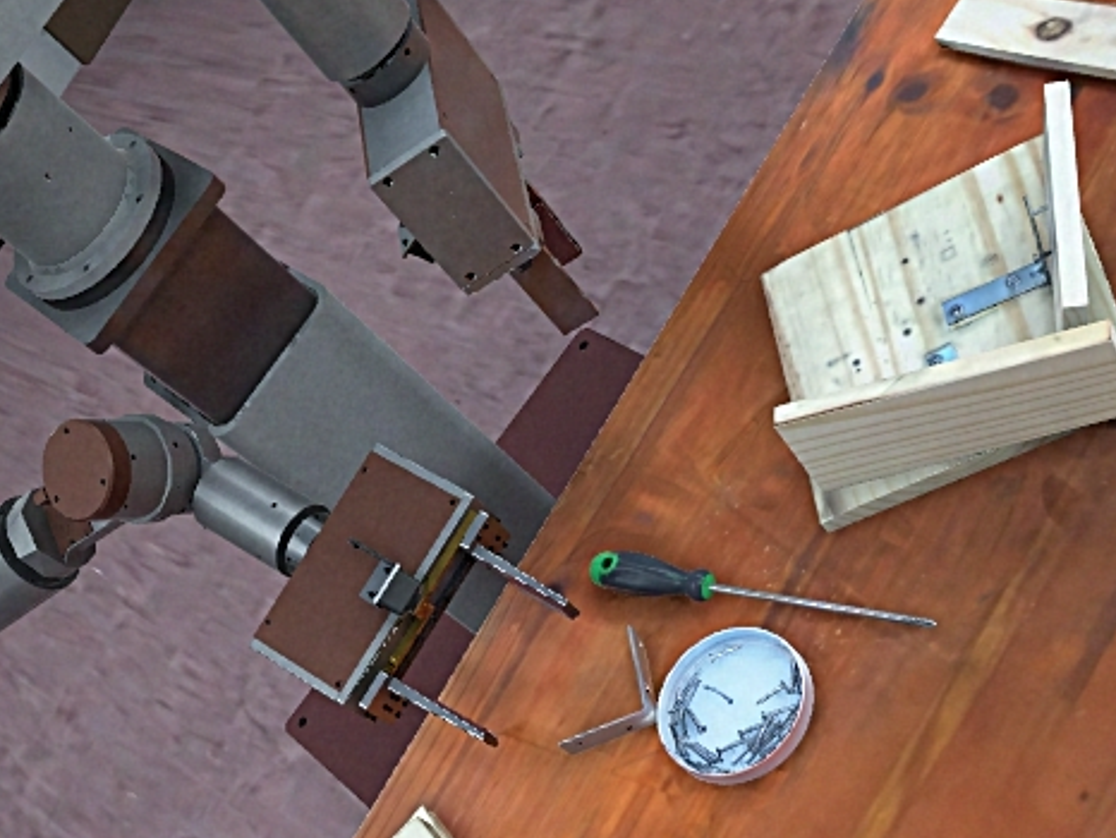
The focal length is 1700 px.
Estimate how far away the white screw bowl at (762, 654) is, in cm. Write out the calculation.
Physical size ≈ 9.6 cm
Edge pixels: (679, 763), (793, 649)
Apparent size = sqrt((793 - 679)^2 + (763 - 649)^2) = 161 px
Distance from the camera = focal length * physical size / apparent size = 1700 * 9.6 / 161 = 101.4 cm
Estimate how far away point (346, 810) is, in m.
2.289
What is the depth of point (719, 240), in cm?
118.2
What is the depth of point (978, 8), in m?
1.126
